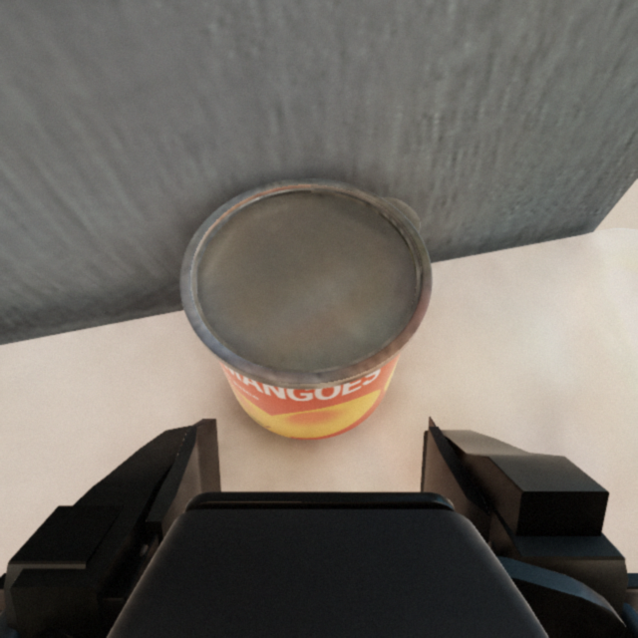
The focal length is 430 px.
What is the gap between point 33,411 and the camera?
0.494ft

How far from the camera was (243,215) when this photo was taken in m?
0.123

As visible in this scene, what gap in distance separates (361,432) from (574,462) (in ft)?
0.230

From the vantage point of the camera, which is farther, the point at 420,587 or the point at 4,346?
the point at 4,346

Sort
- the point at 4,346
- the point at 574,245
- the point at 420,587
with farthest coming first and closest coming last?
the point at 574,245 > the point at 4,346 > the point at 420,587

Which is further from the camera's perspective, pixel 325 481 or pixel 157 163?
pixel 325 481

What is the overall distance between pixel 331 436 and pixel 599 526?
0.292 ft

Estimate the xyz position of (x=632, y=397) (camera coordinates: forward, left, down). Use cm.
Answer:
(15.3, -11.1, 2.8)

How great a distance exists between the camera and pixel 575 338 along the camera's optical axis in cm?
16.5

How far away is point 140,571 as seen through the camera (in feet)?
0.214

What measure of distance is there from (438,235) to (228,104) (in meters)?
0.096

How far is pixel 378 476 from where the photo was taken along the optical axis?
14.0cm

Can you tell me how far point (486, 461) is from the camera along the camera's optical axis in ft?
0.243

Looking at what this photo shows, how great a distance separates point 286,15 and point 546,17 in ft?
0.207

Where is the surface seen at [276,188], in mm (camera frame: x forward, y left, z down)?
(126, 12, -38)

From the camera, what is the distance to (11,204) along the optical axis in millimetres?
115

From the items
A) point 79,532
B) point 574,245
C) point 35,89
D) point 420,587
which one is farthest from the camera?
point 574,245

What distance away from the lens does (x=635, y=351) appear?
16.2 cm

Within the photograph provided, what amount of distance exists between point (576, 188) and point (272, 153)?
118mm

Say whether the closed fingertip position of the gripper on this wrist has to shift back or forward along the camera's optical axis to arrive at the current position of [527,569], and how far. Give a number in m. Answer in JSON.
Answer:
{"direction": "back", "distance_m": 0.057}

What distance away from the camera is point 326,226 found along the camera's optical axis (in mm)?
121

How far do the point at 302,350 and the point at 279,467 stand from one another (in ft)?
0.188

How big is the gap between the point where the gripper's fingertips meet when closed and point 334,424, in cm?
2.2

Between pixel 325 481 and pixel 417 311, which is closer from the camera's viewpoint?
pixel 417 311

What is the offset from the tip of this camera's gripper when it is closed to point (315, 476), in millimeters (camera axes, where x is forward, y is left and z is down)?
(28, 1, 16)

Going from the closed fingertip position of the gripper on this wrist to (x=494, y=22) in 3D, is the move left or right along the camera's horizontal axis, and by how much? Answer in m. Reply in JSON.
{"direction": "right", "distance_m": 0.041}

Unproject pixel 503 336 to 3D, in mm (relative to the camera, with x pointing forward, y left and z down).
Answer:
(165, -71, 7)
